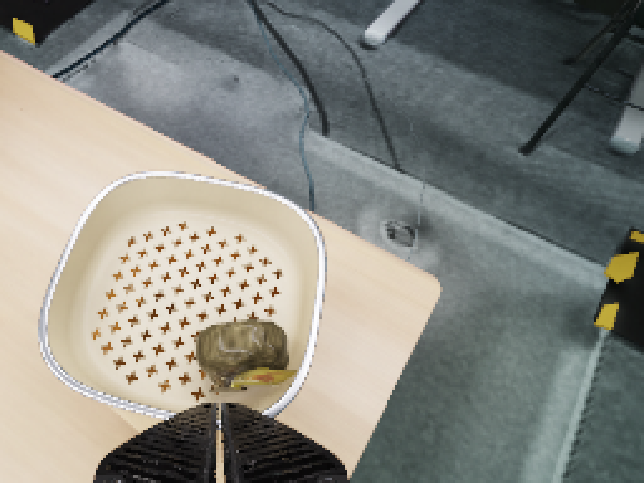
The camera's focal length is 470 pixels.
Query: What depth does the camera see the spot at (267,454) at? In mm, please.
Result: Somewhere near 114 millimetres.
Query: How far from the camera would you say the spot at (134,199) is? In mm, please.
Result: 274 millimetres or so.
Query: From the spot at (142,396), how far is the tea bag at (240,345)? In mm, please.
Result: About 67 millimetres apart.
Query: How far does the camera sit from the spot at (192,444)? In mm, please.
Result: Somewhere near 114 millimetres.
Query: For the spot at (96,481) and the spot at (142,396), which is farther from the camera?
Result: Farther: the spot at (142,396)
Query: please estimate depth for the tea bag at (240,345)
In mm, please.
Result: Maybe 213 millimetres.
